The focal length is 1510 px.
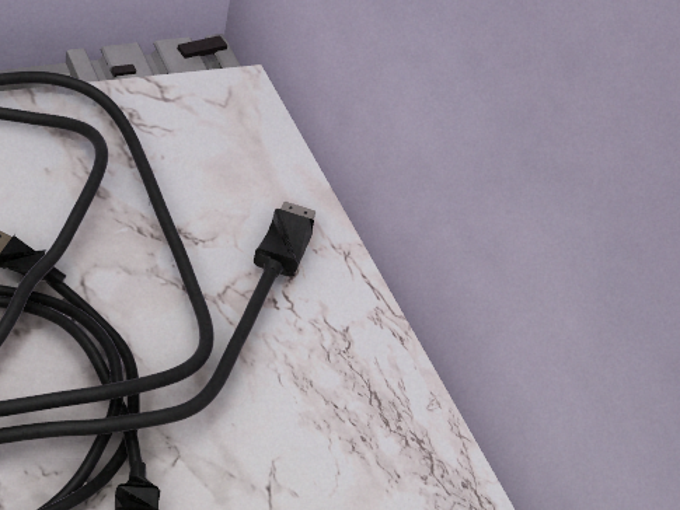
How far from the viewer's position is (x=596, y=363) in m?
0.55

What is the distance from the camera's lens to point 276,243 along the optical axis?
0.69 m

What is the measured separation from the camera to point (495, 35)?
576 millimetres

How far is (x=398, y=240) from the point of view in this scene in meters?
0.68

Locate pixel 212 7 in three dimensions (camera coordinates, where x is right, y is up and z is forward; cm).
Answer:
(-7.0, 13.5, 82.5)

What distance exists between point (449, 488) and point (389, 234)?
0.13 meters

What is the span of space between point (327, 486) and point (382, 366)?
0.07 m

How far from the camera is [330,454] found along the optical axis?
618 mm

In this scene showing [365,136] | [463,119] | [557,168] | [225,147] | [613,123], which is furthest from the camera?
[225,147]

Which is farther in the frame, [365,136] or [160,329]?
[365,136]

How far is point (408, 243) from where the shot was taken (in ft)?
2.20

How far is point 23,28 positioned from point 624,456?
0.41 meters

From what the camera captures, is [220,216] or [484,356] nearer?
[484,356]

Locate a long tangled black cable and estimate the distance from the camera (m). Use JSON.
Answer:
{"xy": [281, 241], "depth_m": 0.689}

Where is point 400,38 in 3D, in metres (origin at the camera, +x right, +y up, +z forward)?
(0.025, 0.092, 0.648)

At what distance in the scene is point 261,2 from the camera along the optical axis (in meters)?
0.79

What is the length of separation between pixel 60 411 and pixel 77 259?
88 millimetres

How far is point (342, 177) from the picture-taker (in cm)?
72.4
